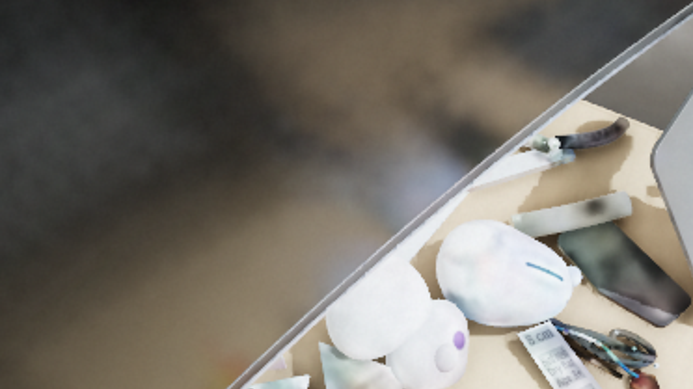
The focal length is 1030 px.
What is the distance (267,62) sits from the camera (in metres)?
0.317

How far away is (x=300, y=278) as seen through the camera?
0.437 metres

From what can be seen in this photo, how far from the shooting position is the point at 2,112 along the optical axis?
0.818 feet

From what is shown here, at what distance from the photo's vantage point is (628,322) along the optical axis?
570mm

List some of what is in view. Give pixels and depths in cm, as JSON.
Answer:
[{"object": "small reddish-brown trinket", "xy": [639, 386], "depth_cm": 54.5}, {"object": "pale blue soft toy", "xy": [526, 276], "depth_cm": 54.5}, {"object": "white round toy", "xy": [364, 319], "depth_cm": 52.4}]

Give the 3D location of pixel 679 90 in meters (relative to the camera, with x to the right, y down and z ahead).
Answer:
(0.264, -0.083, 0.789)

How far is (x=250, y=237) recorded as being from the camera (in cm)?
38.1

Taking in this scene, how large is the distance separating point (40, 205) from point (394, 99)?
0.155 meters

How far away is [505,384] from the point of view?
1.828 feet

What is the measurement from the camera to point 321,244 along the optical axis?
1.415 ft

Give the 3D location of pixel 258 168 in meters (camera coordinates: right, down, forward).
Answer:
(-0.029, -0.009, 0.354)

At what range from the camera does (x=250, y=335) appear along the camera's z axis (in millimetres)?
435

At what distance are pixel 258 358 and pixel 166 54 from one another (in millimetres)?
207

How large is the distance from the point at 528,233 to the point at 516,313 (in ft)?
0.201

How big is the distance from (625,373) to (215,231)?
29.1cm
